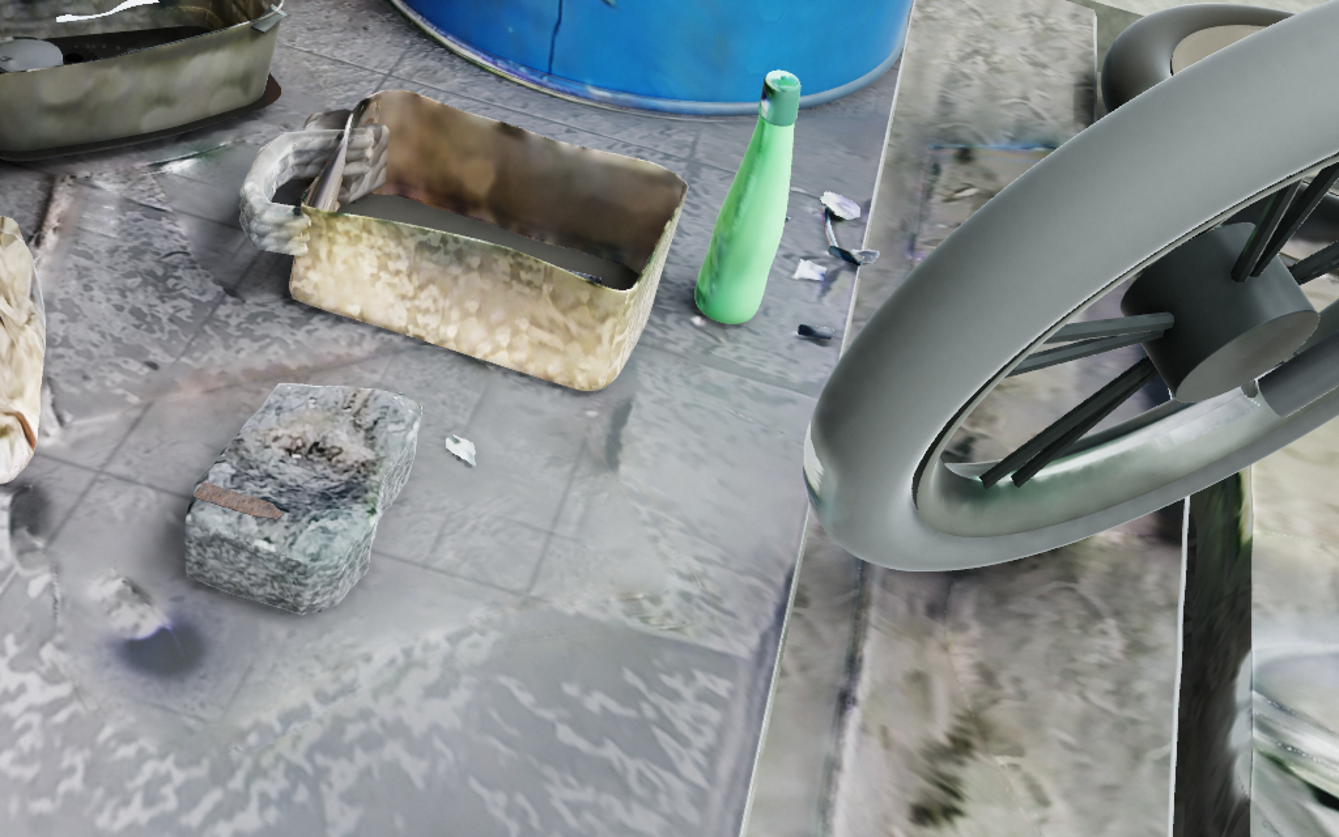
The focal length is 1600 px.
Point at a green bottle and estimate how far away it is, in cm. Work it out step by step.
Location: (735, 256)
Edges: (719, 211), (782, 231)
Size in pixels = √((782 - 719)² + (231 - 211)²) = 66 px
Physical size ≈ 5.3 cm
Depth = focal length × physical size / size in pixels = 1600 × 5.3 / 66 = 128.5 cm
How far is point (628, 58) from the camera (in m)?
1.540
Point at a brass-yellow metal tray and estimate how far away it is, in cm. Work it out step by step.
Location: (409, 262)
Edges: (252, 164), (656, 289)
Size in pixels = √((656 - 252)² + (289 - 164)²) = 423 px
Physical size ≈ 32.5 cm
Depth = focal length × physical size / size in pixels = 1600 × 32.5 / 423 = 122.9 cm
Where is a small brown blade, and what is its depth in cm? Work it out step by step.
Location: (247, 505)
Edges: (197, 489), (280, 515)
Size in pixels = √((280 - 197)² + (515 - 489)²) = 87 px
Physical size ≈ 5.4 cm
Depth = focal length × physical size / size in pixels = 1600 × 5.4 / 87 = 99.3 cm
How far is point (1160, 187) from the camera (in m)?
0.769
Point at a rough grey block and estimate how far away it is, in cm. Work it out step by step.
Location: (318, 468)
Edges: (214, 462), (382, 513)
Size in pixels = √((382 - 214)² + (513 - 462)²) = 176 px
Physical size ≈ 11.1 cm
Depth = focal length × physical size / size in pixels = 1600 × 11.1 / 176 = 100.9 cm
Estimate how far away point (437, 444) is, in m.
1.160
